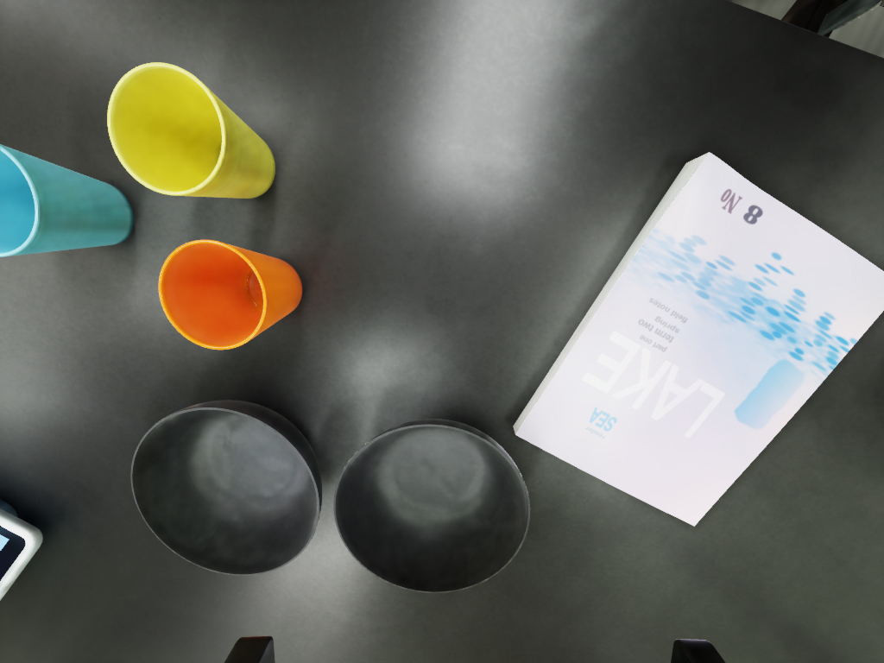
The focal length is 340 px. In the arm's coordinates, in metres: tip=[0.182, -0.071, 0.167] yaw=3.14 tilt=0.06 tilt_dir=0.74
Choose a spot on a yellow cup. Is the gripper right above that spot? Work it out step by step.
Yellow cup: pixel (154, 114)
Where the gripper would land: (460, 353)
Gap right in the image ≈ -0.218 m
Gap up in the image ≈ 0.190 m
Image right, in the arm's axes = (cos(yaw), sin(yaw)) = (cos(3.14), sin(3.14)) = (-1.000, 0.002)
Image up, in the arm's axes = (-sin(yaw), cos(yaw)) = (-0.002, -1.000)
Move = gap right × image right + gap up × image up = -0.218 × (-1.000, 0.002) + 0.190 × (-0.002, -1.000) = (0.218, -0.190) m
Target = tip + move = (0.182, -0.071) + (0.218, -0.190) = (0.400, -0.261) m
Length of the move = √(0.218² + (-0.190)²) = 0.289 m
Lined up (within 0.02 m)? 0.289 ≥ 0.02, so no
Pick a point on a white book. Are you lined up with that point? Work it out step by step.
White book: pixel (678, 438)
Where the gripper would land: (460, 353)
Gap right in the image ≈ 0.202 m
Gap up in the image ≈ -0.075 m
Image right, in the arm's axes = (cos(yaw), sin(yaw)) = (cos(3.14), sin(3.14)) = (-1.000, 0.002)
Image up, in the arm's axes = (-sin(yaw), cos(yaw)) = (-0.002, -1.000)
Move = gap right × image right + gap up × image up = 0.202 × (-1.000, 0.002) + (-0.075) × (-0.002, -1.000) = (-0.202, 0.075) m
Target = tip + move = (0.182, -0.071) + (-0.202, 0.075) = (-0.020, 0.004) m
Length of the move = √((-0.202)² + 0.075²) = 0.215 m
Lined up (within 0.02 m)? 0.215 ≥ 0.02, so no
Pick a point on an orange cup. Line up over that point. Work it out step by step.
Orange cup: pixel (230, 315)
Where the gripper would land: (460, 353)
Gap right in the image ≈ -0.198 m
Gap up in the image ≈ 0.043 m
Image right, in the arm's axes = (cos(yaw), sin(yaw)) = (cos(3.14), sin(3.14)) = (-1.000, 0.002)
Image up, in the arm's axes = (-sin(yaw), cos(yaw)) = (-0.002, -1.000)
Move = gap right × image right + gap up × image up = -0.198 × (-1.000, 0.002) + 0.043 × (-0.002, -1.000) = (0.198, -0.043) m
Target = tip + move = (0.182, -0.071) + (0.198, -0.043) = (0.380, -0.114) m
Length of the move = √(0.198² + (-0.043)²) = 0.203 m
Lined up already (within 0.02 m)? 0.203 ≥ 0.02, so no
